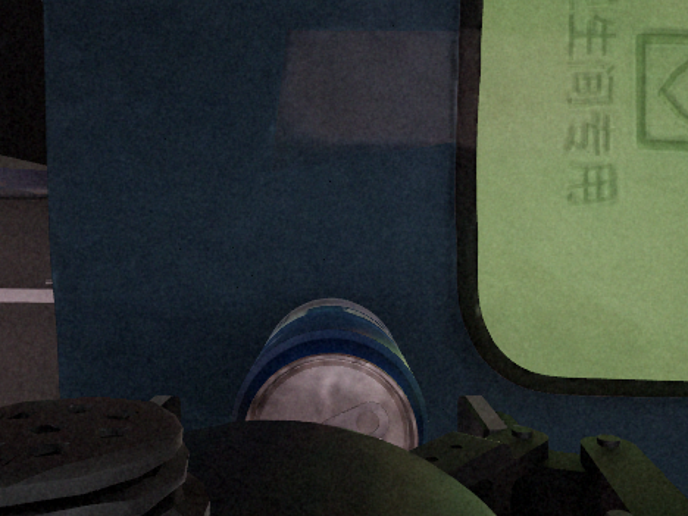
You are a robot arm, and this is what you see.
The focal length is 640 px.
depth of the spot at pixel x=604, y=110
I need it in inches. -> The camera is 11.7 in from the spot at pixel x=604, y=110.
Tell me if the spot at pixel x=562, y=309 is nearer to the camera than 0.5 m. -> Yes
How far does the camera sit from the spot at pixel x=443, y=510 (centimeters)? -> About 6.2 cm from the camera.
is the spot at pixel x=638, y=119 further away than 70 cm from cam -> No
